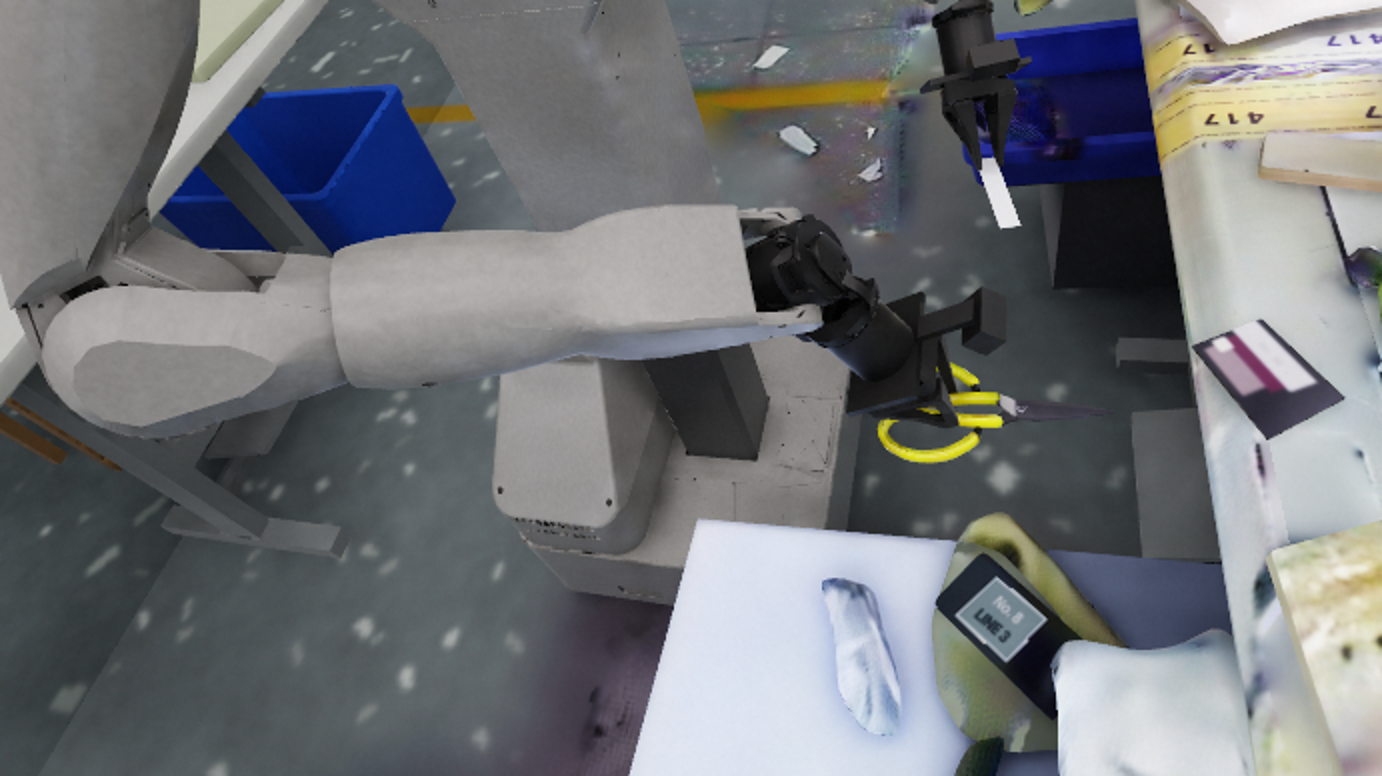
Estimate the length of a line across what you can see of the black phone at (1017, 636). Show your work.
Real size ~ 7.6 cm
Endpoints: (992, 662), (1045, 608)
Apparent size = sqrt((1045 - 992)**2 + (662 - 608)**2) = 76 px
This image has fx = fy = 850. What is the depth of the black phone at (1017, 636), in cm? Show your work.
Distance from the camera = focal length * real size / apparent size = 850 * 7.6 / 76 = 85.0 cm
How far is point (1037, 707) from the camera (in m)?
0.799
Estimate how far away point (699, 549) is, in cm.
99.9
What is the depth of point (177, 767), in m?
1.522
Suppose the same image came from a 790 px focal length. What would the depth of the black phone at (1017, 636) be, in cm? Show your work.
Distance from the camera = focal length * real size / apparent size = 790 * 7.6 / 76 = 79.0 cm
